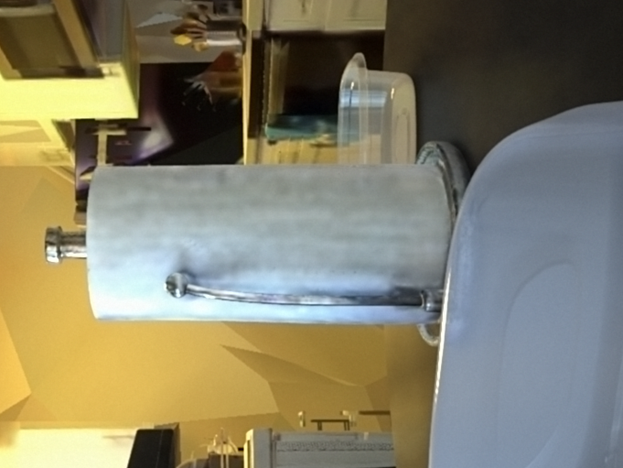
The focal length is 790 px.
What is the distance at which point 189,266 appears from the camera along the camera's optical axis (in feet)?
2.00

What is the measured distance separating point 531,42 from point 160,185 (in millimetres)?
291

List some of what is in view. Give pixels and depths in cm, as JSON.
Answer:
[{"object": "empty clear plastic container", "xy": [381, 114], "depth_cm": 76.6}]

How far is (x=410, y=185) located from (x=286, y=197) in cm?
9.8

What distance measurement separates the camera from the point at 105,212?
1.986 feet

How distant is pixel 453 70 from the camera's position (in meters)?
0.66

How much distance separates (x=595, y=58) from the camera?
0.41 metres

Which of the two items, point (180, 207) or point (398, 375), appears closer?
point (180, 207)

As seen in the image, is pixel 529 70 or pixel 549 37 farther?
pixel 529 70

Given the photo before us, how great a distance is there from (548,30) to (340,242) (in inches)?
8.70

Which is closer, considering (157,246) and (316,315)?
(157,246)

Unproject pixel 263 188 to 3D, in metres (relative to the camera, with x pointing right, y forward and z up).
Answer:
(-0.038, 0.626, 0.036)

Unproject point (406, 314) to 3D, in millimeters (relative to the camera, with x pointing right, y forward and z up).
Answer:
(75, 647, -65)

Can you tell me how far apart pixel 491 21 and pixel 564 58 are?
12.9 cm

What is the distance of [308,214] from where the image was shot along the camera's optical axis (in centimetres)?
61.7

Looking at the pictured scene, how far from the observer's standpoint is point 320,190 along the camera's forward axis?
0.63 metres

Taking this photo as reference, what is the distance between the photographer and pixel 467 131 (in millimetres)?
617

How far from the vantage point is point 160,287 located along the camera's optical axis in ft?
2.01
